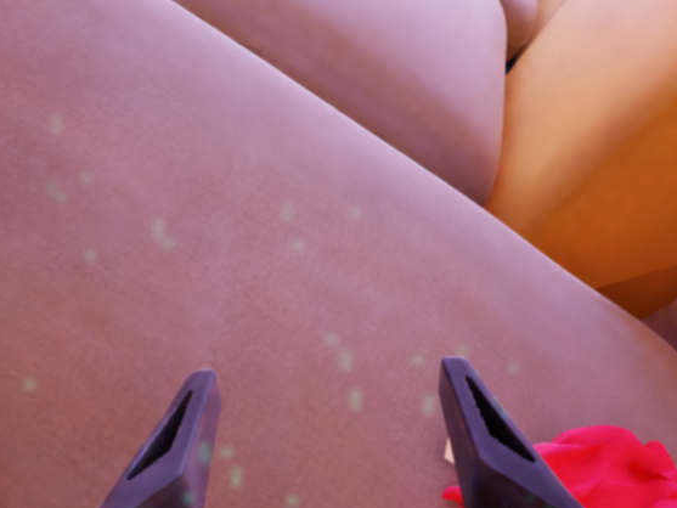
farther object (the spot at pixel [517, 468] | the spot at pixel [362, 24])	The spot at pixel [362, 24].
farther object (the spot at pixel [451, 411] | the spot at pixel [490, 164])	The spot at pixel [490, 164].
farther object (the spot at pixel [597, 267] | the spot at pixel [582, 68])	The spot at pixel [582, 68].
real distance the spot at pixel [582, 68] to the spot at pixel [451, 411]	949mm.
the spot at pixel [490, 164] / the spot at pixel [517, 468] distance	724mm.
the spot at pixel [597, 267] / the spot at pixel [362, 24] distance	467mm.
the spot at pixel [120, 326] depth from viewpoint	241mm.
